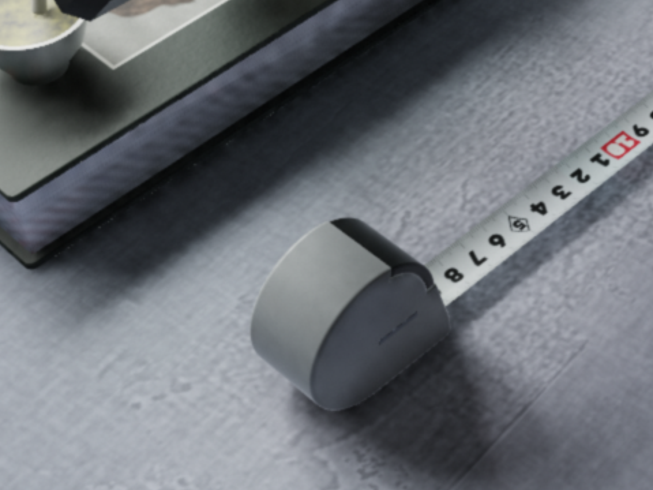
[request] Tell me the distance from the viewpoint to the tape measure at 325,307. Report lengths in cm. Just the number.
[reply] 42.1
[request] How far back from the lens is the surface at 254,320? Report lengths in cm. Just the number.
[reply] 43.5
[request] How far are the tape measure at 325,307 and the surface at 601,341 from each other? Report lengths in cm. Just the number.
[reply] 9.4
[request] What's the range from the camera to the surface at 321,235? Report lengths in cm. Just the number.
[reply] 43.3
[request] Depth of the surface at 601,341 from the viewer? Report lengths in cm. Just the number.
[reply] 46.7
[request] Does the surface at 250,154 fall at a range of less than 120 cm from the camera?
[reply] yes
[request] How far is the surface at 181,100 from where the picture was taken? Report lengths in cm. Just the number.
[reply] 50.7
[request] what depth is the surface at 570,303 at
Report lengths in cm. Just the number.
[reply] 47.7
